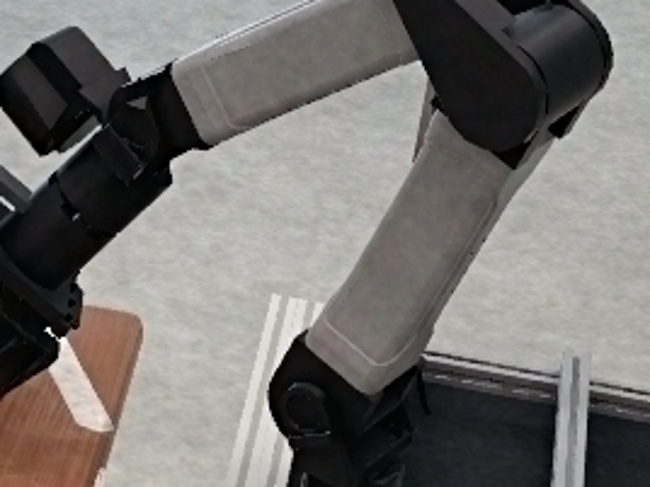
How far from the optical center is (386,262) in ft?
5.651

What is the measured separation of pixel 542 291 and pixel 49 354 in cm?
177.7

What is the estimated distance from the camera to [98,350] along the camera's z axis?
2053mm

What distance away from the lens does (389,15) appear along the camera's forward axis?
164.9 cm

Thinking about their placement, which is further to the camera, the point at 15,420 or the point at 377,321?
the point at 15,420

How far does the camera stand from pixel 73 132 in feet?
5.997

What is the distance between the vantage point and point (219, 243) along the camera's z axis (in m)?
3.563

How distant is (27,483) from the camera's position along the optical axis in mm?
1900

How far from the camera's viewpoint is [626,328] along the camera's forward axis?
11.586 ft

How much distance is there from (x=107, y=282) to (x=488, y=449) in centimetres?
142.8

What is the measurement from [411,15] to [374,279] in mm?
183

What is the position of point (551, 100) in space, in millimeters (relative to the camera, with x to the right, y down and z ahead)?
(124, -79, 1614)

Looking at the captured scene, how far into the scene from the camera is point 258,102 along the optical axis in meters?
1.730

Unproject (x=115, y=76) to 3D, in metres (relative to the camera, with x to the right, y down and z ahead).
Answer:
(-0.131, -0.105, 1.830)

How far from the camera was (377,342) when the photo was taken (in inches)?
68.63

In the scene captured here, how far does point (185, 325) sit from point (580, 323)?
48.8 cm

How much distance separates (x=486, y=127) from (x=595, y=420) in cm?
54.5

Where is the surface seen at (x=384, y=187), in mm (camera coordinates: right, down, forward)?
(76, -71, 3750)

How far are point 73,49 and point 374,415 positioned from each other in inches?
11.64
